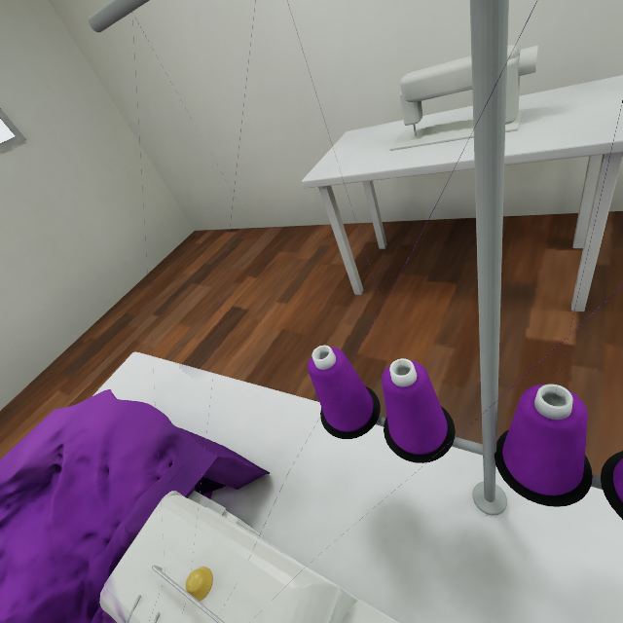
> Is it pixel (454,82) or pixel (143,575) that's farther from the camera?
pixel (454,82)
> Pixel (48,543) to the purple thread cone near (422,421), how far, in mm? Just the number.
625
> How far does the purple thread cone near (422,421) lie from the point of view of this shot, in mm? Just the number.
369
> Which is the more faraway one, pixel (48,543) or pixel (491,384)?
pixel (48,543)
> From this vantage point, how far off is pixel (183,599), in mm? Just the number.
320
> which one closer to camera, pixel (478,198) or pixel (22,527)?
pixel (478,198)
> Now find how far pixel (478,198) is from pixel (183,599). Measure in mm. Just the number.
410
